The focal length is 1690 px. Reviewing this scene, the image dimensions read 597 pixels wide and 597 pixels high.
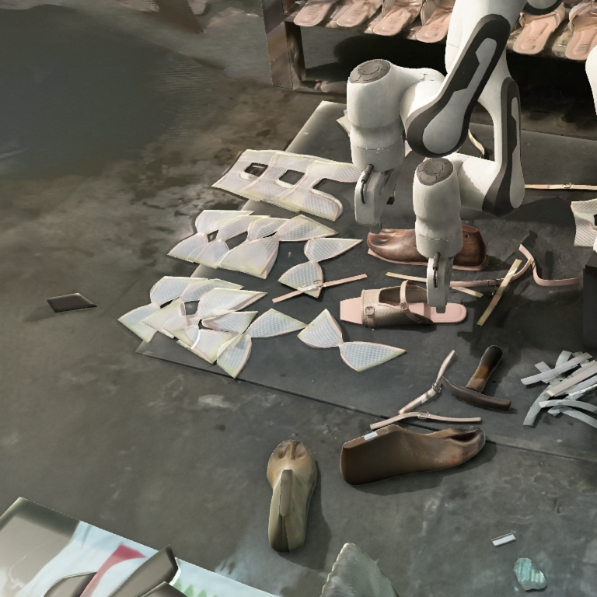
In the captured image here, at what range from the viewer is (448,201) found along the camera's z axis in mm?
3102

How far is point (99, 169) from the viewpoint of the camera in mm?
3871

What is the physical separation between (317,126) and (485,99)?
0.882m

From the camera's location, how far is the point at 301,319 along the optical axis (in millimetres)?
3341

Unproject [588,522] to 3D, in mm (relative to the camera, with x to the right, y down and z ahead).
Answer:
(485, 375, 2824)

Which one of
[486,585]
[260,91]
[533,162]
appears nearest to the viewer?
[486,585]

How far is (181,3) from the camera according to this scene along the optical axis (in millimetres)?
4497

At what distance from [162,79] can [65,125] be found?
287mm

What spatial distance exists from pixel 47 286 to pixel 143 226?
26.9cm

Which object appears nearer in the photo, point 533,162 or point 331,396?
point 331,396

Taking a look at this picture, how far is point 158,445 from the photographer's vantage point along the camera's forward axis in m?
3.088

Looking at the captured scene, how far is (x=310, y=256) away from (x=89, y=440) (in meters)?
0.658

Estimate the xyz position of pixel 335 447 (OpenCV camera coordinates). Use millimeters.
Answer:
(66, 268, 3041)

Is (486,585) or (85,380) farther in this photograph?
(85,380)

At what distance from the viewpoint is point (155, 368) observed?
10.734ft

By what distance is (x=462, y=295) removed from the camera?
3.352 m

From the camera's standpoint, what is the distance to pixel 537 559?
108.99 inches
